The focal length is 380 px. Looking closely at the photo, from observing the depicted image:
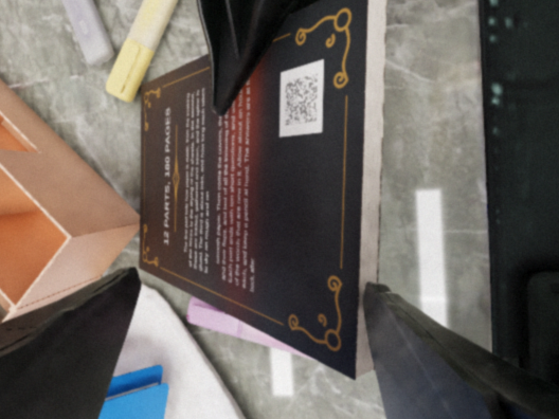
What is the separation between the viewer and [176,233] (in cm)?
25.1

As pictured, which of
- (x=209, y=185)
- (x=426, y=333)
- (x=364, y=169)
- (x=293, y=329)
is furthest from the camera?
(x=209, y=185)

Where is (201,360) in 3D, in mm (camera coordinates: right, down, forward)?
(-61, 116, 292)

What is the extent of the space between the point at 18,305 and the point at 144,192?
4.40 inches

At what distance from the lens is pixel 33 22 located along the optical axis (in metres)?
0.309

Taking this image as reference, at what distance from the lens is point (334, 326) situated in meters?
0.152

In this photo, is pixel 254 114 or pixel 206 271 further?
pixel 206 271

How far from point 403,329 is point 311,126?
8.7cm

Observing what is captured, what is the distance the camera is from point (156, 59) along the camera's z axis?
0.295 metres

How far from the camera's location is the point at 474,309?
0.276m

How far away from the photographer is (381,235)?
28.1 cm

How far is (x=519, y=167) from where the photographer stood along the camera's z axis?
26.2 centimetres

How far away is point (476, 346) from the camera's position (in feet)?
0.296

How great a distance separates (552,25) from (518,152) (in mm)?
82

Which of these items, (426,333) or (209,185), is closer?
(426,333)

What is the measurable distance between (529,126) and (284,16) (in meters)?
0.189

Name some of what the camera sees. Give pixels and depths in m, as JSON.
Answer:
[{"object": "black book", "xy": [266, 208], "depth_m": 0.181}]

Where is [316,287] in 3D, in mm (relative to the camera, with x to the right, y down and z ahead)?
(14, 32, 159)
